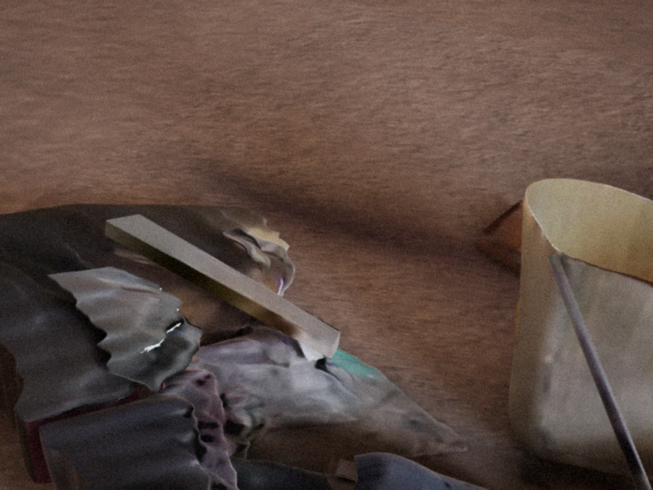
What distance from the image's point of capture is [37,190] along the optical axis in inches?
71.64

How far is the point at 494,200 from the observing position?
189.9cm

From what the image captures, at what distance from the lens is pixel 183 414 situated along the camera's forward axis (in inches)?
47.78

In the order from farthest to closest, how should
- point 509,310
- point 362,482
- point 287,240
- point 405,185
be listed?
point 405,185, point 287,240, point 509,310, point 362,482

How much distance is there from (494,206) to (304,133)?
0.330 meters

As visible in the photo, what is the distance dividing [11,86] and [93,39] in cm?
24.4

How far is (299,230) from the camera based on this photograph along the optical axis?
1777mm

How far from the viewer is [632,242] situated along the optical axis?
147.4 cm

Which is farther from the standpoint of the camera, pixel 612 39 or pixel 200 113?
pixel 612 39

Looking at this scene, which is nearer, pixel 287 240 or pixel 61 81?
pixel 287 240

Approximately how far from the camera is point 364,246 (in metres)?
1.753

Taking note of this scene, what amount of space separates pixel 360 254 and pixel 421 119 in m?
0.458

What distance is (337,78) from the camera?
2.252 meters

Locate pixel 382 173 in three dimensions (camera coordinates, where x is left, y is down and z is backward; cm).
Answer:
(-7.9, -10.1, -194.8)

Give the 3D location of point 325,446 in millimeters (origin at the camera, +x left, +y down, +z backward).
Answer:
(1, 201, -1378)

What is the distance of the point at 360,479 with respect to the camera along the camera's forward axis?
1.234 m

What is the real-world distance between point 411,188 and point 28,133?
21.82 inches

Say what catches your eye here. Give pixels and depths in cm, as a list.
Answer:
- grey crumpled sheet (123, 299): 131.7 cm
- plank (292, 322): 138.2 cm
